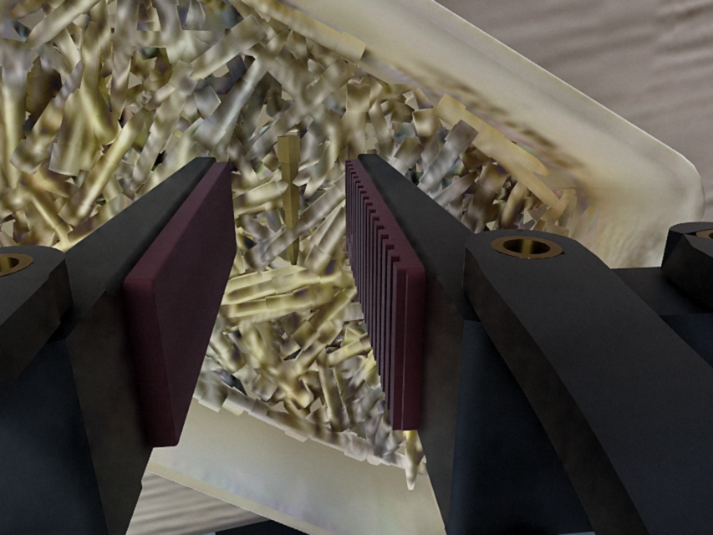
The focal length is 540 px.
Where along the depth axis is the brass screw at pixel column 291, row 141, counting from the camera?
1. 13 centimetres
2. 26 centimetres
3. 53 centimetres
1
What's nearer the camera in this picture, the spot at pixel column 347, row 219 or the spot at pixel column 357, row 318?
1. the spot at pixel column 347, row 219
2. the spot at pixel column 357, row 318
1
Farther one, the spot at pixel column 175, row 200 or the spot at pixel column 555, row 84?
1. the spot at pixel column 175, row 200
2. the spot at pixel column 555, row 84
2
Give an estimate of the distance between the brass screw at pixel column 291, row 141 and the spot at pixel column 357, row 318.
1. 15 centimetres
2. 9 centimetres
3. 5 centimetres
3
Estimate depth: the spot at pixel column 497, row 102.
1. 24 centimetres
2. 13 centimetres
2
